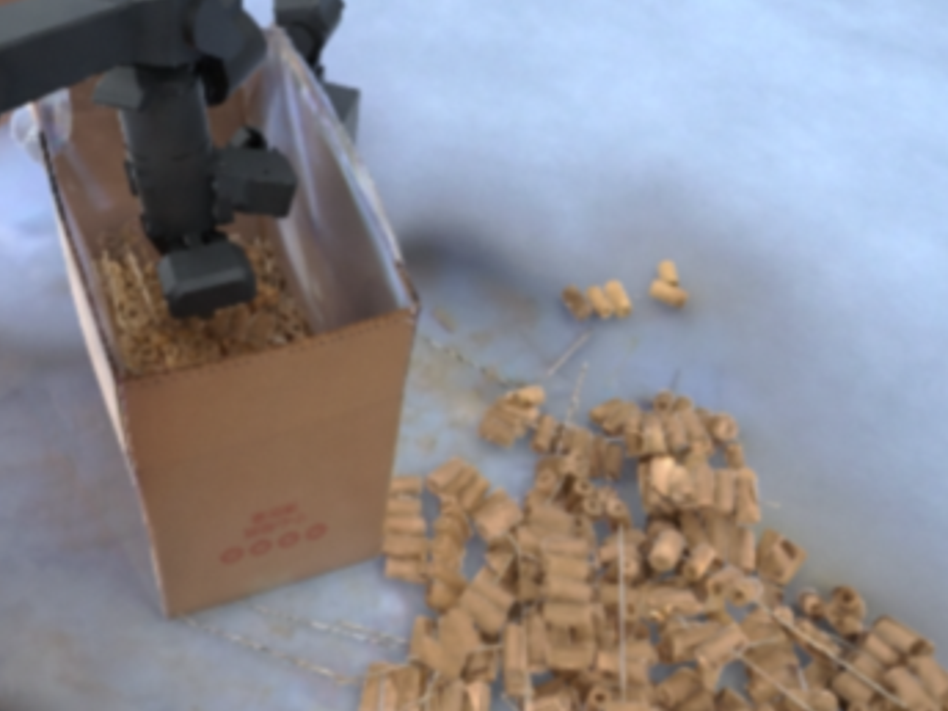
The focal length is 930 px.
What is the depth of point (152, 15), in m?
0.54
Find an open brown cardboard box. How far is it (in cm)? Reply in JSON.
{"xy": [249, 428], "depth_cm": 62.3}
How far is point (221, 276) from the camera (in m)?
0.63
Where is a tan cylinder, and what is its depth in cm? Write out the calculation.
Position in the image: (646, 439)
Edges: (623, 436), (738, 429)
Size in pixels = √((738 - 623)² + (436 - 429)²) = 115 px
Actual size ≈ 11.3 cm
Distance from the camera = focal length · actual size / size in pixels = 930 · 11.3 / 115 = 91.4 cm
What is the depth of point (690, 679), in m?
0.79
